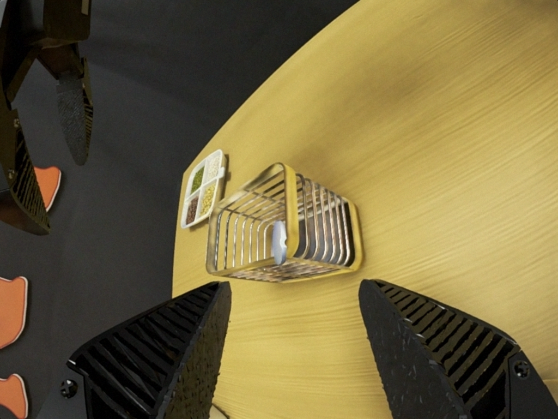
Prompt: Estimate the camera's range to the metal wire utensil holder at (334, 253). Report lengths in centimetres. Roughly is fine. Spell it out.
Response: Eighteen centimetres

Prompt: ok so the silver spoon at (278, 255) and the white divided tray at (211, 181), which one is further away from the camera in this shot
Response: The white divided tray

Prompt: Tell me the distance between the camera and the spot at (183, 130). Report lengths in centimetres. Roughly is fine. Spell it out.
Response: Ninety-four centimetres

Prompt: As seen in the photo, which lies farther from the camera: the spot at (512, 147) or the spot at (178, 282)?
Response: The spot at (178, 282)

